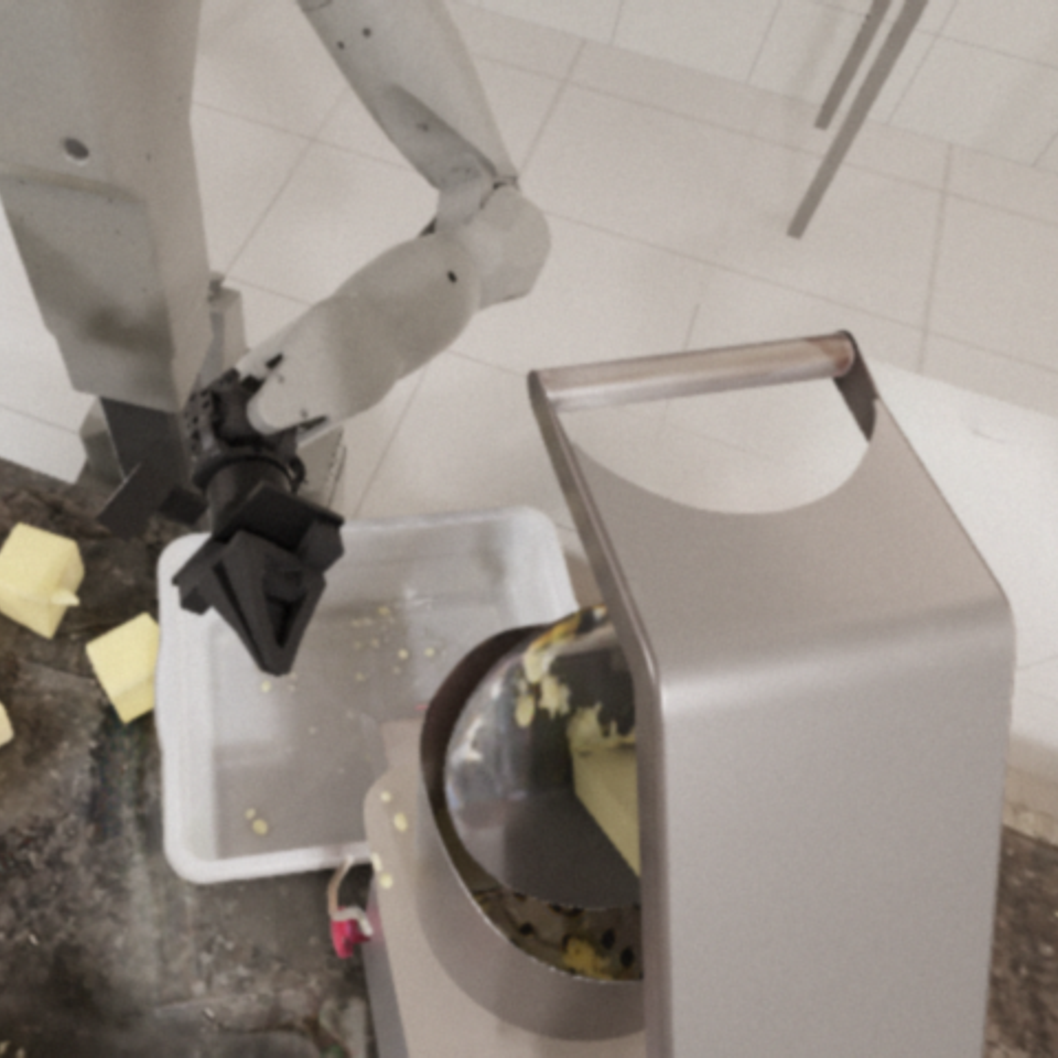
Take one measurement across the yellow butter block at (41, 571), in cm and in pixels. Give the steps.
Physical size ≈ 11.0 cm
Edges: (15, 619), (61, 536)
Apparent size = √((61 − 15)² + (619 − 536)²) = 95 px
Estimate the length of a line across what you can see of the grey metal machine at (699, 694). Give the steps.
Physical size ≈ 21.9 cm
Edges: (472, 694), (1013, 694)
Apparent size = 1013 − 472 = 541 px
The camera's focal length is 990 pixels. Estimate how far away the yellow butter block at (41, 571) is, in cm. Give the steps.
Distance from the camera = focal length × physical size ÷ apparent size = 990 × 11.0 ÷ 95 = 114.6 cm
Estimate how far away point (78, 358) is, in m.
1.36
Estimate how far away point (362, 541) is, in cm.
105.0
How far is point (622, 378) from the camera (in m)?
0.35
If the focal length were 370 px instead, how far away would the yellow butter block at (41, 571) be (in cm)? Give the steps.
Distance from the camera = focal length × physical size ÷ apparent size = 370 × 11.0 ÷ 95 = 42.8 cm
